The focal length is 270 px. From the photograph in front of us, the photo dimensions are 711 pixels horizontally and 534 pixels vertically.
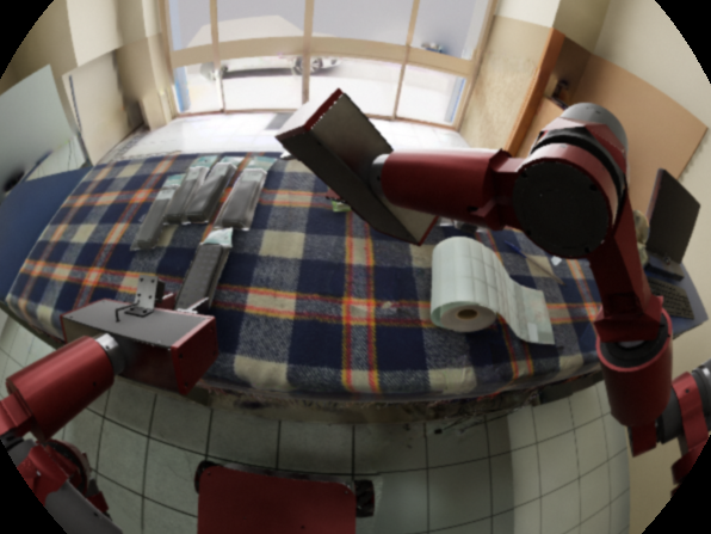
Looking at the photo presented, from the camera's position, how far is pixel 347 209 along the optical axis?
49.5cm

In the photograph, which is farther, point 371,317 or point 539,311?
point 539,311

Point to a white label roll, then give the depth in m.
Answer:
[481,277], 0.334 m

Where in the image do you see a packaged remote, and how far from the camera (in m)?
(183, 194), 0.453 m

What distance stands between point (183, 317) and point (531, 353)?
0.47m

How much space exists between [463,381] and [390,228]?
229mm

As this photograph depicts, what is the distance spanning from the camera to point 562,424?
113.3 cm

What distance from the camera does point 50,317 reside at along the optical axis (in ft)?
0.90

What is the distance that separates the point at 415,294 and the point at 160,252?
0.44 m

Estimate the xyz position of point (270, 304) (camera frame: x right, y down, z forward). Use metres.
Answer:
(-0.119, 0.052, 0.368)

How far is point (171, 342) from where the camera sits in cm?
16.7

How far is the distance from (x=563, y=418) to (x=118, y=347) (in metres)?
1.98

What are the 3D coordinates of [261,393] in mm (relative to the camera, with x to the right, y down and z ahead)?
(-128, 175, 335)

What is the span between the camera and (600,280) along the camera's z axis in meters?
0.13

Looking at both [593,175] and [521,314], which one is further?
[521,314]

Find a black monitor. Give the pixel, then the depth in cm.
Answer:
(659,220), 49.0 cm

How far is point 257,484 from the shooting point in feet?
2.19

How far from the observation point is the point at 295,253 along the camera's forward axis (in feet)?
1.40

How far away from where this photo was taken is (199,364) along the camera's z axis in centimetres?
19.6

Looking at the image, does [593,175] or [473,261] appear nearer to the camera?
[593,175]
